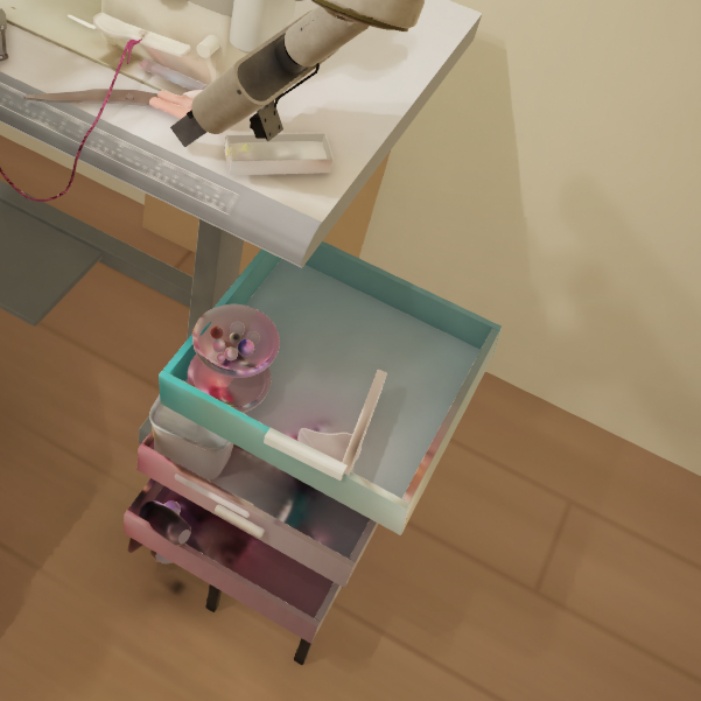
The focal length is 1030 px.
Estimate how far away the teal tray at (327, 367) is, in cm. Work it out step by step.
Real size ≈ 31.2 cm
Edges: (213, 308), (453, 432)
Apparent size = sqrt((453 - 213)^2 + (432 - 308)^2) = 270 px
Depth = focal length * real size / apparent size = 1030 * 31.2 / 270 = 119.0 cm
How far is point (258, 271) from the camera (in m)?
1.305
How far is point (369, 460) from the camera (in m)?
1.167
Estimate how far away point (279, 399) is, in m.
1.211
